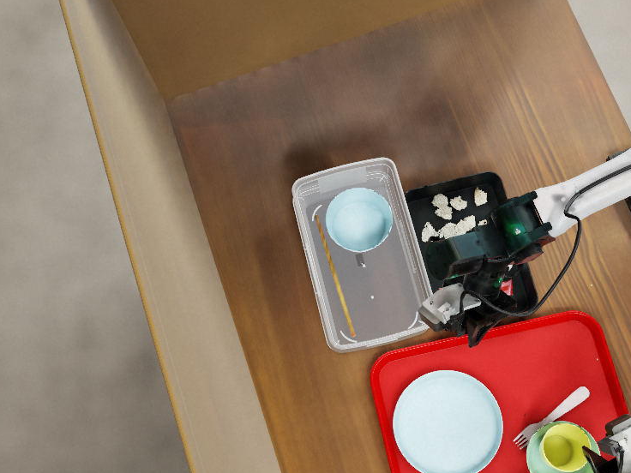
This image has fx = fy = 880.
Question: Does the gap between the lens and the yellow cup near column 572, row 440 exceed 64 centimetres?
Answer: Yep.

Question: Need the farther of the light blue plate near column 459, row 426 and pixel column 68, row 275 from the camera. Reply in plain English.
Answer: I'd go with pixel column 68, row 275.

Question: Which has more distance from the camera: pixel column 167, row 281 or the white fork near column 565, row 404? Reply in plain English.
Answer: The more distant is the white fork near column 565, row 404.

